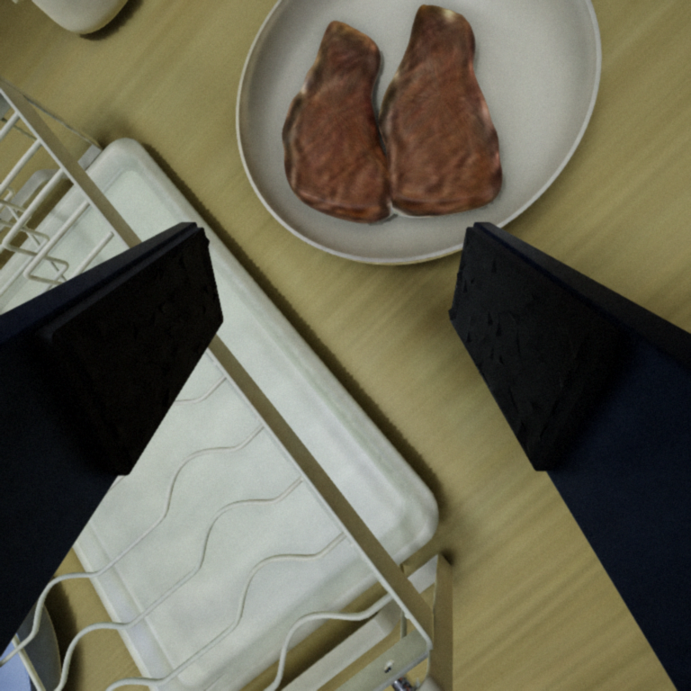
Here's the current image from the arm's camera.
Pixel (121, 112) closer than the white dish rack @ (402, 602)? True or false? false
what's the gap in depth from pixel (298, 558) to pixel (410, 431)
Report lengths in centimetres. Round it. Spell it out. five centimetres
How much farther than the brown steak @ (435, 142) is pixel (272, 277) from the camera in centimetres? Round it. Spell it out. five centimetres
